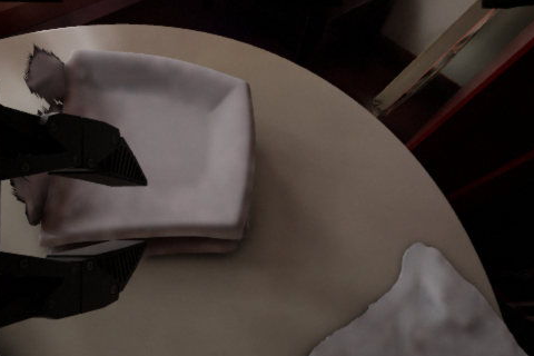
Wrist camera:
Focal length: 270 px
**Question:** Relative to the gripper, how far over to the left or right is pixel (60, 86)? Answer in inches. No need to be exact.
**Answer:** left 4 inches

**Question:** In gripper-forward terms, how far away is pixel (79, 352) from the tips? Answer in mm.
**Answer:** 37 millimetres

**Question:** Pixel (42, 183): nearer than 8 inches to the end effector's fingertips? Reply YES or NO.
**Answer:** YES

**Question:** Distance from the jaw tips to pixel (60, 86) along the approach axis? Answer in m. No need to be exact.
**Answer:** 0.07 metres

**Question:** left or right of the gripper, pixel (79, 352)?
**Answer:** left

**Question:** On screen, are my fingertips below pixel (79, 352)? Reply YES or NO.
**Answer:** NO

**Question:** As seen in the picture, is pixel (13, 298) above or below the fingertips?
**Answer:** below

